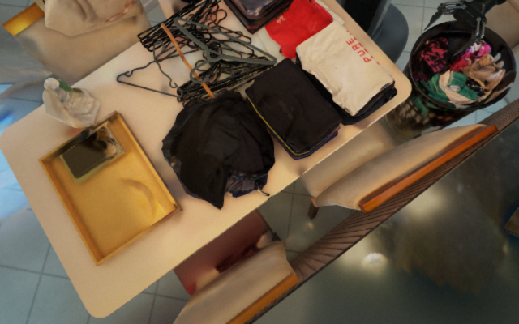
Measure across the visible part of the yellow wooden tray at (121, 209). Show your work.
True size: about 32.8 cm
Opposite edges: (68, 213), (151, 160)
Apparent size = sqrt((151 - 68)^2 + (213 - 160)^2) = 98 px
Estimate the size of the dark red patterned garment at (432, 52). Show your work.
True size: about 18.0 cm
Opposite edges: (430, 77), (434, 38)
Apparent size = sqrt((434 - 430)^2 + (77 - 38)^2) = 39 px
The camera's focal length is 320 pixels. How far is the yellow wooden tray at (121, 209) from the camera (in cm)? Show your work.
Distance = focal length * true size / apparent size = 320 * 32.8 / 98 = 107.1 cm
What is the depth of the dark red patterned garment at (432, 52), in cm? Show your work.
Distance = focal length * true size / apparent size = 320 * 18.0 / 39 = 147.7 cm
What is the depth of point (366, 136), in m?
1.411
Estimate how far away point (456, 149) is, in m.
0.844
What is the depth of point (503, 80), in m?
1.399
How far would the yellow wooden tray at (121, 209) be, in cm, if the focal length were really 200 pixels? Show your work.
Distance = focal length * true size / apparent size = 200 * 32.8 / 98 = 66.9 cm
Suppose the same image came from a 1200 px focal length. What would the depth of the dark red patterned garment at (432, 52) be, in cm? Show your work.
Distance = focal length * true size / apparent size = 1200 * 18.0 / 39 = 553.8 cm
